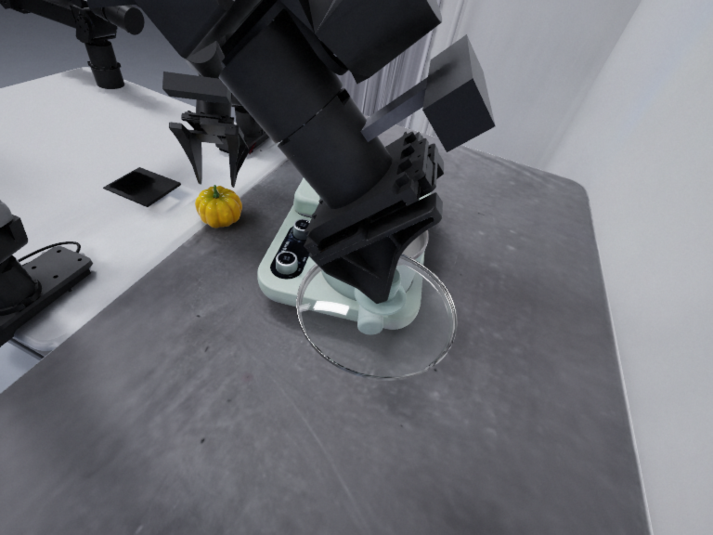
Please report the distance between the lens and point <611, 391>. In mm, please. Answer in a sentence.
Along the camera's viewing axis, point <611, 391> is 542 millimeters out.

How far off is point <373, 496> from whoever took this picture (mm)? Answer in a sentence.
Point <373, 496> sits 400 millimeters from the camera.

Does the yellow pumpkin seen at <210, 204> fall at a range of less than 400 millimeters from the camera? Answer yes or no.
no

